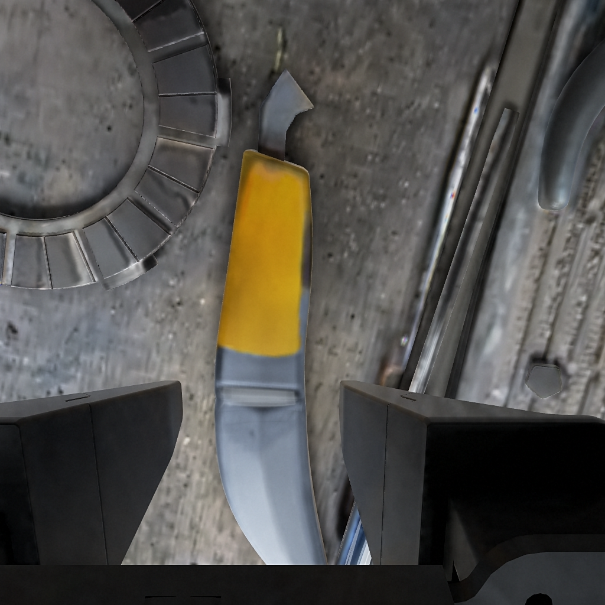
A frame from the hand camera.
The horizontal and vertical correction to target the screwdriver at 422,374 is 0.043m to the right and 0.001m up.
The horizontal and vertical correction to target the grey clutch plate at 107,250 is 0.041m to the left and 0.034m up.
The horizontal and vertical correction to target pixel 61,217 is 0.053m to the left and 0.043m up.
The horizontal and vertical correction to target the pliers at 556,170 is 0.072m to the right and 0.056m up.
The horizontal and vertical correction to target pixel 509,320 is 0.066m to the right and 0.016m up.
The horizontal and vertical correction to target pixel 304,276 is 0.011m to the right and 0.030m up.
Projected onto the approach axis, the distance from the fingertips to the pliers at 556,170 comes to 0.008m.
